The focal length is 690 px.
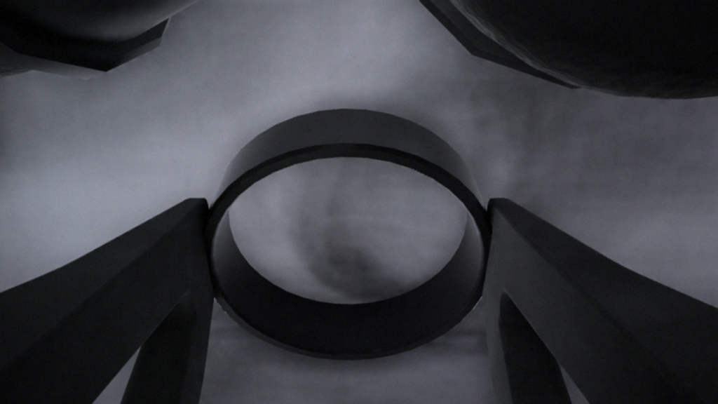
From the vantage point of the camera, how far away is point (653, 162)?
0.110 meters

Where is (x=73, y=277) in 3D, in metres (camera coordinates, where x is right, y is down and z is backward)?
(-0.027, 0.007, -0.067)

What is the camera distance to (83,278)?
66 mm

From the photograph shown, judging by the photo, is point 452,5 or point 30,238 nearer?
point 452,5

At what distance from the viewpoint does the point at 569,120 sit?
0.356 feet

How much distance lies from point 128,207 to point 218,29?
37mm

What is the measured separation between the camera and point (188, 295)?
0.305 feet

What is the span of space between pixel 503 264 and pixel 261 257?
0.162 feet

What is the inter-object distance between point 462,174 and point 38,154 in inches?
2.88

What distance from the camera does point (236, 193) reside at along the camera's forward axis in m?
0.094

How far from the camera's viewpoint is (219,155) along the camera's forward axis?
0.116 metres

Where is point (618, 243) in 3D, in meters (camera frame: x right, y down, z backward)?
(0.044, 0.007, -0.117)

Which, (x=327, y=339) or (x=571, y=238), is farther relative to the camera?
(x=327, y=339)

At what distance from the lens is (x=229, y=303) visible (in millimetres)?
108

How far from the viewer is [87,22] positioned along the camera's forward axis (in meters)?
0.070

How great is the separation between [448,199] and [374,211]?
0.042 feet

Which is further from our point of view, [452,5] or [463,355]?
[463,355]
